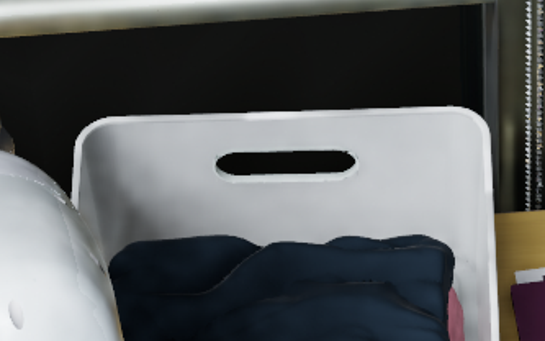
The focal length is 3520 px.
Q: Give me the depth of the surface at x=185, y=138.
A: Looks like 8.1ft.
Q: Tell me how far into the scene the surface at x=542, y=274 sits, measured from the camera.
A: 8.4ft or so.
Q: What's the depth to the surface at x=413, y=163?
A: About 8.2ft.
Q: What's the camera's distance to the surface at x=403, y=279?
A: Somewhere near 7.8ft.
